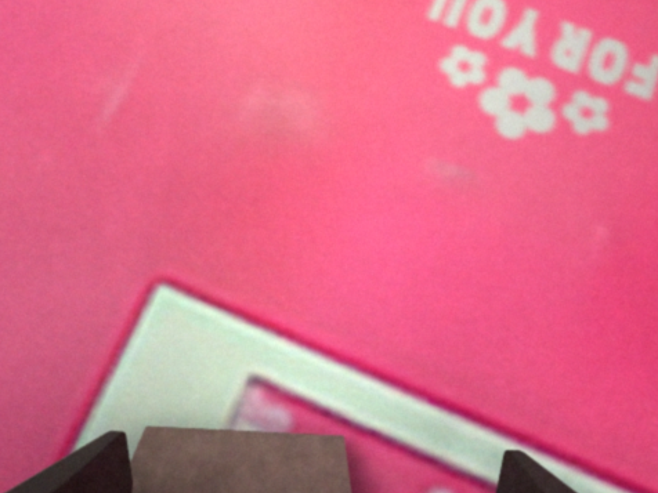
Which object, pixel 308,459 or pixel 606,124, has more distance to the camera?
pixel 606,124
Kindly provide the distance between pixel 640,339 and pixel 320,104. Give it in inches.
3.7in
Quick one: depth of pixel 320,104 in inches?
5.8in
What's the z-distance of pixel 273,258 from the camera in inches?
5.4in
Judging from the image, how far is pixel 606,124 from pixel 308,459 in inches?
4.3in
